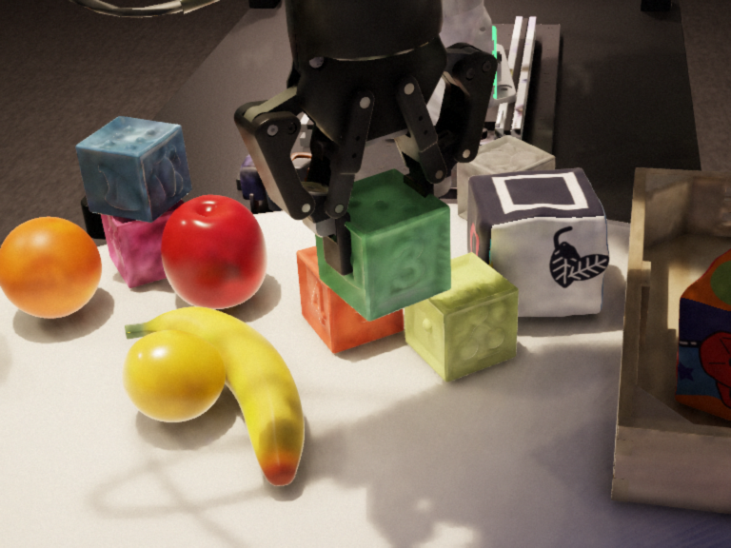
Compute the norm of the vector from the blue cube seen at (126, 160) to the red fruit seen at (213, 236). (Unit: cm) Answer: My estimate is 8.6 cm.
Compute the norm of the vector from the orange fruit seen at (55, 266) to pixel (148, 134). (Unit: cm) Answer: My estimate is 11.8 cm.
Compute the norm of the vector from the yellow banana seen at (239, 353) to the yellow green cube seen at (466, 313). (Unit: cm) Answer: My estimate is 14.1 cm.
Compute the norm of the vector from the yellow fruit seen at (183, 371) to pixel (381, 483). (Unit: cm) Answer: My estimate is 13.2 cm.
Compute the norm of the vector from pixel (25, 322) to pixel (317, 180). (Unit: cm) Answer: My estimate is 31.0 cm.
Compute the norm of the vector from pixel (52, 279) to pixel (459, 77). (Unit: cm) Answer: My estimate is 32.8 cm.
In terms of distance from the camera, by what margin does the blue cube seen at (126, 160) exceed the yellow fruit seen at (183, 371)? (Unit: cm) Answer: My estimate is 11.7 cm.
I want to know how far pixel (317, 180) is from the camera. (Unit: cm) Answer: It's 55.2 cm away.
